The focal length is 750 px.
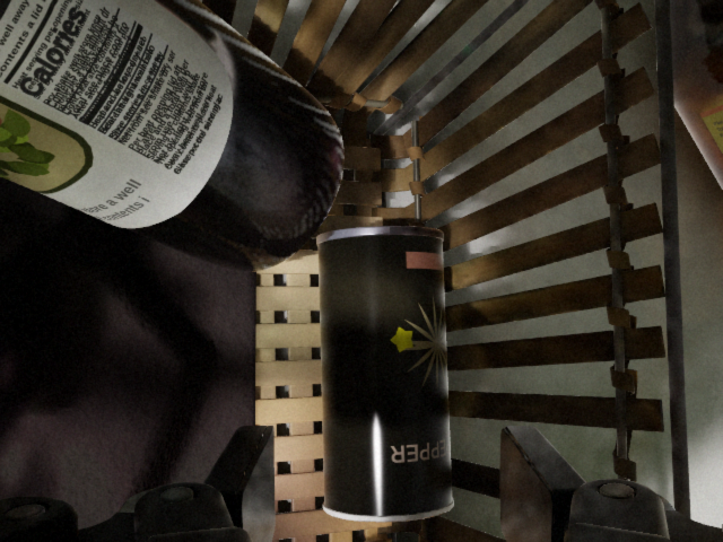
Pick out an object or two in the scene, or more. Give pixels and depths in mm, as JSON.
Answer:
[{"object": "slatted basket", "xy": [372, 35], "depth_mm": 236}, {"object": "pepper shaker", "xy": [389, 373], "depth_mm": 222}]

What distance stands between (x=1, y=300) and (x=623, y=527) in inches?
6.82

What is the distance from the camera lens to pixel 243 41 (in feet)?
0.630

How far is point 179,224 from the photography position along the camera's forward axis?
0.190m

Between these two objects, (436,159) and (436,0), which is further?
(436,0)

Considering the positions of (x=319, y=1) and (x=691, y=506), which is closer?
(x=319, y=1)

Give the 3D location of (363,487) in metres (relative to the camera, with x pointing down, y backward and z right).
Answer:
(0.064, -0.221, 0.001)

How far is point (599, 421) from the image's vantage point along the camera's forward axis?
20.9cm

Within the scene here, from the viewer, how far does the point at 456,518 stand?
10.95 inches

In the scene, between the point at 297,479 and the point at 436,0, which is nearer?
the point at 297,479

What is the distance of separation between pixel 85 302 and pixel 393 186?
0.115m

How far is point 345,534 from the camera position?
10.03 inches

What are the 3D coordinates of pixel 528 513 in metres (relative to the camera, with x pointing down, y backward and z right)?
(0.041, -0.126, 0.028)

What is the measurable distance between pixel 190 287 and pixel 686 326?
0.213 meters

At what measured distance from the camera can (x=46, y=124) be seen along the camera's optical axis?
155 millimetres

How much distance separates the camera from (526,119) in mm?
304

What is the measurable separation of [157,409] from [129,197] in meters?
0.069

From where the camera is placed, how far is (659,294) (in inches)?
7.79
